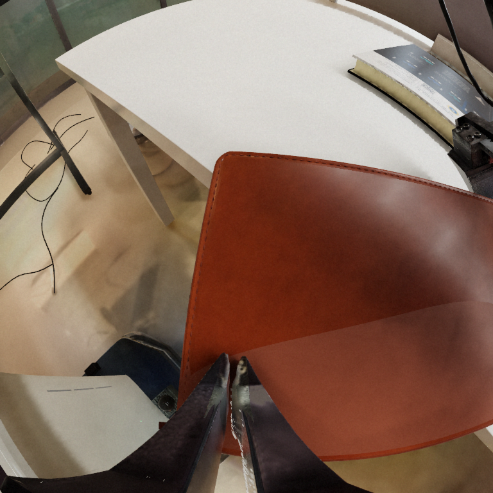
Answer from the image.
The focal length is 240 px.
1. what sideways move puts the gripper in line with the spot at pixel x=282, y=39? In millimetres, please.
Maybe 52 millimetres right.
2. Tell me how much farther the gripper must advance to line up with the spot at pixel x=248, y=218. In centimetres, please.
About 3.4 centimetres.
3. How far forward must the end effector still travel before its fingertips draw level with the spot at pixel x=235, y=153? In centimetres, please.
About 5.4 centimetres along the axis.
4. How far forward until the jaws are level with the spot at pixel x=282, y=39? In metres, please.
0.227 metres in the pointing direction.
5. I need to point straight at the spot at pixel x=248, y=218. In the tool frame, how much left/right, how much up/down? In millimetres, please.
Shift 6 millimetres right and 52 millimetres up.
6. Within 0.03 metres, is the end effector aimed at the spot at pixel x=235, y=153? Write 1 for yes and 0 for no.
0
